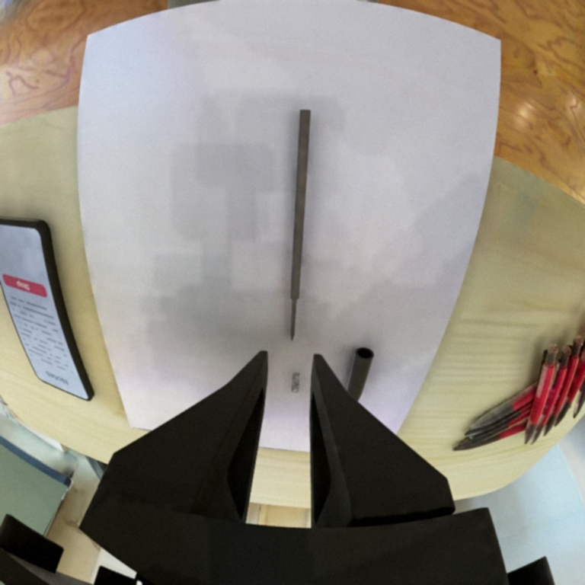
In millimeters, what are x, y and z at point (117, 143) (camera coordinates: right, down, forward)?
(-82, -70, 108)

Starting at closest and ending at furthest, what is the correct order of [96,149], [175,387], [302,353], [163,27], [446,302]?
1. [163,27]
2. [96,149]
3. [446,302]
4. [302,353]
5. [175,387]

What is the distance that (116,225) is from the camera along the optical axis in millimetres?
129

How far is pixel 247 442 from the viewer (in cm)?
9.1

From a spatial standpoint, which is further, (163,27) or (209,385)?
(209,385)

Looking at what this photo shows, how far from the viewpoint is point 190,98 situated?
0.10 m

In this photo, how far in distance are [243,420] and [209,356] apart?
104mm

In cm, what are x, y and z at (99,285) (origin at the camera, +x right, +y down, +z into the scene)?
(-11.4, -0.4, 14.7)

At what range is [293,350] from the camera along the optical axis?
0.16m

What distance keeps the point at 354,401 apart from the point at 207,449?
1.57 inches

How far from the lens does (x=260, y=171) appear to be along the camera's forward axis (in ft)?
0.38

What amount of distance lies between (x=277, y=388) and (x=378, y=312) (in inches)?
3.14

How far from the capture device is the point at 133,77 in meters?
0.09

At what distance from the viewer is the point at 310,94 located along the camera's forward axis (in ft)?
0.32

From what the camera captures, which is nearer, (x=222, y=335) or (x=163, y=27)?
(x=163, y=27)

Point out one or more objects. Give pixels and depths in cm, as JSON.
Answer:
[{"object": "black phone", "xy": [30, 314], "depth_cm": 15.6}, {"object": "thin dark ink refill", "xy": [305, 147], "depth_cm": 10.5}]

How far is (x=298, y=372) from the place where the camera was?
0.17 m

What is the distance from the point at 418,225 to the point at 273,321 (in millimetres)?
86
